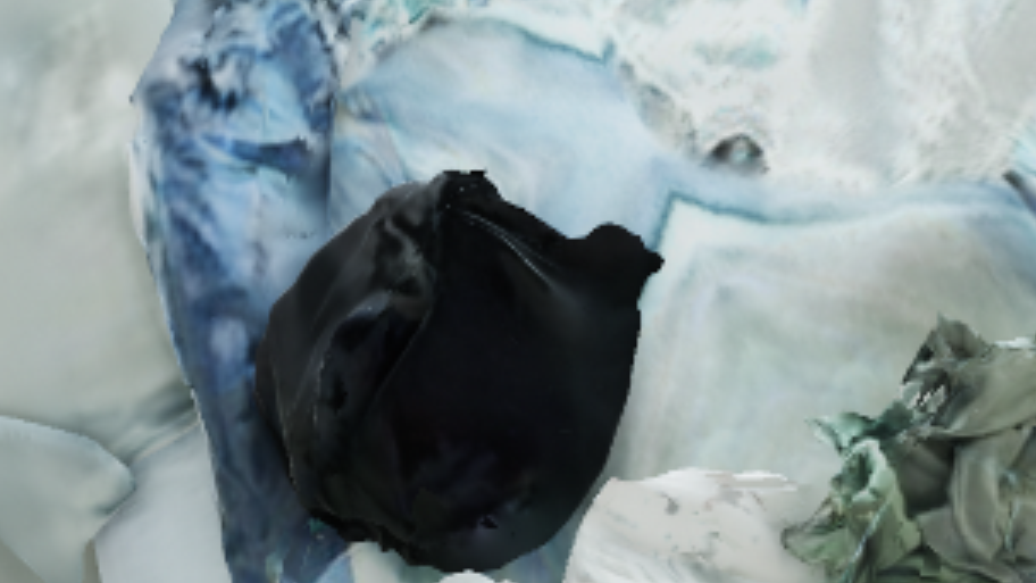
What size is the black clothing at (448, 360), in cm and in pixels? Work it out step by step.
True size ≈ 29.0 cm
Edge pixels: (378, 541), (510, 201)
Size in pixels = sqrt((510 - 378)^2 + (541 - 201)^2) = 365 px
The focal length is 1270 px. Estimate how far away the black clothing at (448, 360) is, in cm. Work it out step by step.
Distance from the camera = focal length * true size / size in pixels = 1270 * 29.0 / 365 = 100.9 cm
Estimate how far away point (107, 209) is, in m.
1.197
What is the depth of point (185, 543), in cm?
113.2
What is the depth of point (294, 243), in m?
1.166
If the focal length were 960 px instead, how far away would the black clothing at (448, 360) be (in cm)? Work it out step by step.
Distance from the camera = focal length * true size / size in pixels = 960 * 29.0 / 365 = 76.3 cm
